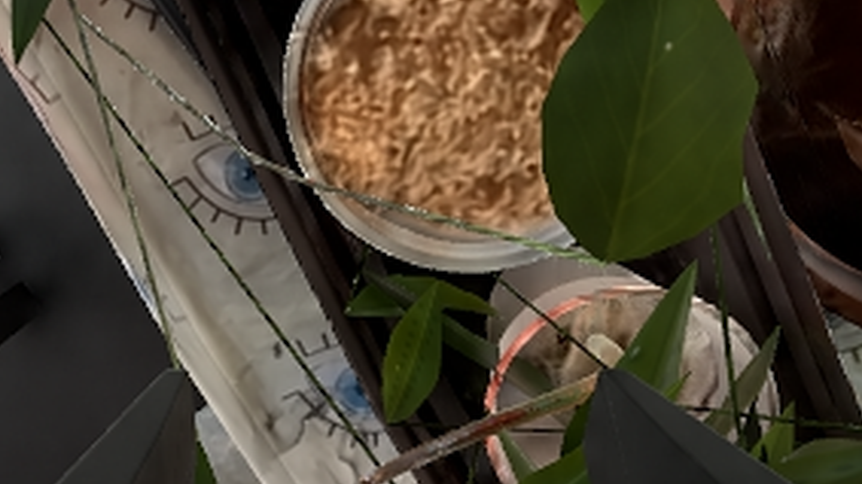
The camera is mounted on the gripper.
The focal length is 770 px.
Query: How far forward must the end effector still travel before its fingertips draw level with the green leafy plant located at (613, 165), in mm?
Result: approx. 29 mm
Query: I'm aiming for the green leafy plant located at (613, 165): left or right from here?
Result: right
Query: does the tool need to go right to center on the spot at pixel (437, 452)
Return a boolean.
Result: true
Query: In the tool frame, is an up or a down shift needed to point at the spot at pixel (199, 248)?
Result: down
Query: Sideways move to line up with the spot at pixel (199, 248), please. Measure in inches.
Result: 2.9 in left
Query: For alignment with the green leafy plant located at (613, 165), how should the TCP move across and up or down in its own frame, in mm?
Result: 34 mm right / 19 mm up
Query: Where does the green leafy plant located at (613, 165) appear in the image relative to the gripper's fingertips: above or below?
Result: above
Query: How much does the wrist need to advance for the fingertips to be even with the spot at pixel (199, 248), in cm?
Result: approx. 27.4 cm
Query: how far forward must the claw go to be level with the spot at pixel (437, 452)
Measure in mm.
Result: approx. 48 mm
